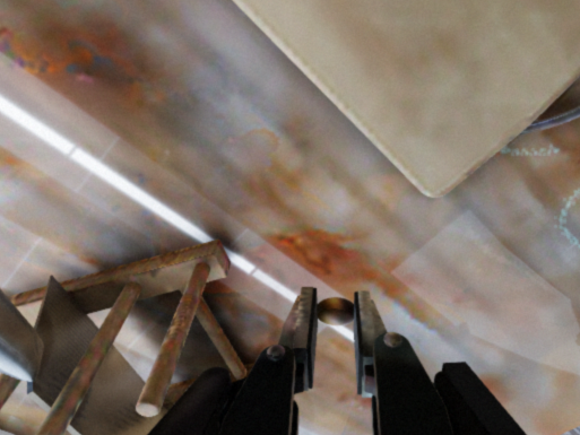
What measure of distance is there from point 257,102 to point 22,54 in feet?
0.356

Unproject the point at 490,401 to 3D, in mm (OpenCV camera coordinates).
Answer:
(55, 51, 98)

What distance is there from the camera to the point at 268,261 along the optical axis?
249 mm

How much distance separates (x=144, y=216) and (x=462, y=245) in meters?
0.202

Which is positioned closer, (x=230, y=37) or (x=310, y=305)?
(x=310, y=305)

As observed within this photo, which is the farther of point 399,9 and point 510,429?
point 399,9

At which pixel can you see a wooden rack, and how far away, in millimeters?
(182,266), 231 millimeters

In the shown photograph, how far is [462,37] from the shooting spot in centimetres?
16.3

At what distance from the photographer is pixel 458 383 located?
0.104 m

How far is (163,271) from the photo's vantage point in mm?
233

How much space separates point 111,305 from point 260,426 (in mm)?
178

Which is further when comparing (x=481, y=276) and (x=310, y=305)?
(x=481, y=276)

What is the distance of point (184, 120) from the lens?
20.4cm

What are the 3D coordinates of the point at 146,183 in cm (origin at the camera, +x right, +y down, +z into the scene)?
(-7.9, -1.9, 22.3)

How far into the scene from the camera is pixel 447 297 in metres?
0.263

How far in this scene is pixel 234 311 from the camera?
271mm

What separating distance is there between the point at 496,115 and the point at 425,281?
0.124 metres

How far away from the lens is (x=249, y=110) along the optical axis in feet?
0.657
